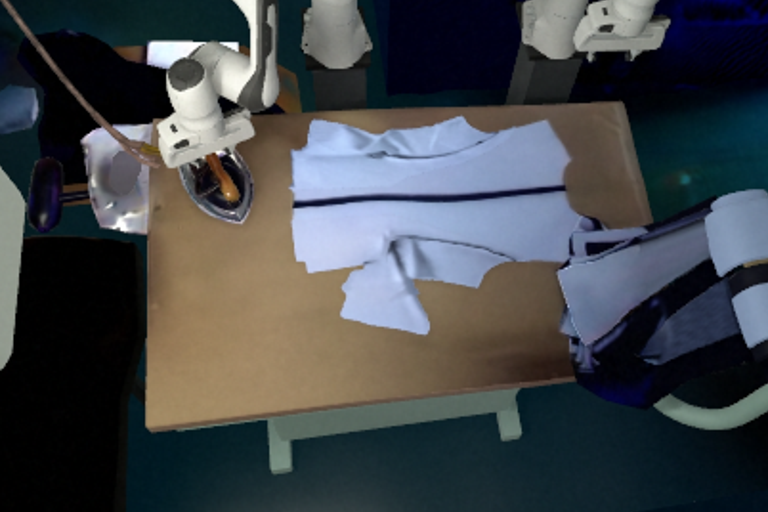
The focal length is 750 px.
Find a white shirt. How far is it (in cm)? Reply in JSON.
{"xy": [480, 190], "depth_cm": 189.8}
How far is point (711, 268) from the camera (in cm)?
159.0
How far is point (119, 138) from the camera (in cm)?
179.1
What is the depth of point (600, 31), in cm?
160.5
